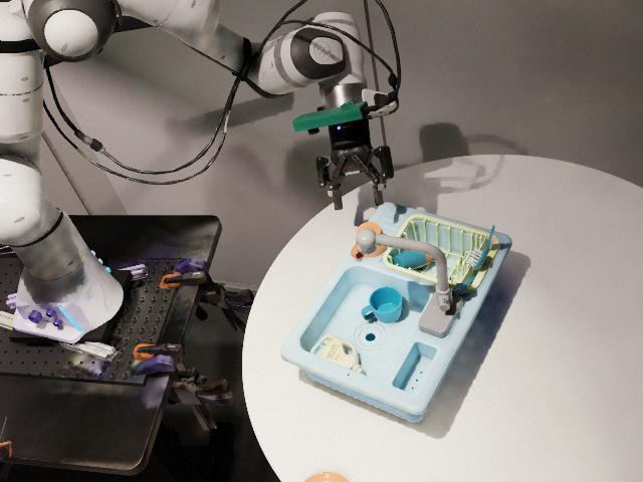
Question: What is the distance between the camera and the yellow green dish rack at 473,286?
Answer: about 1.19 metres

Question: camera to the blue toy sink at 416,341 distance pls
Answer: about 1.14 metres

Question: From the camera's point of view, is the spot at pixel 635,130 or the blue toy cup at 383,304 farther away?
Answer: the spot at pixel 635,130

